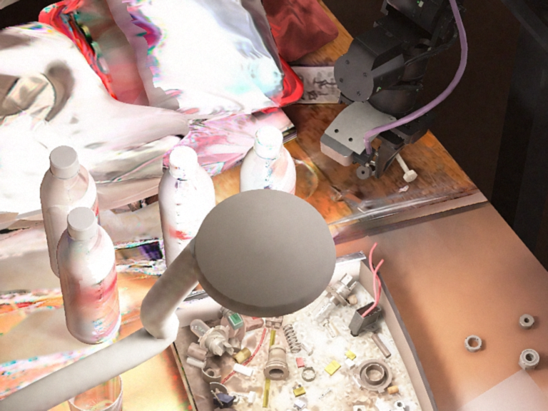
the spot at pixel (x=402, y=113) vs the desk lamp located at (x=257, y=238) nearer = the desk lamp located at (x=257, y=238)
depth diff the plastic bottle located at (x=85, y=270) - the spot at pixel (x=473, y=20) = -1.40 metres
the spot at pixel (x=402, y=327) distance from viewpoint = 2.18 metres
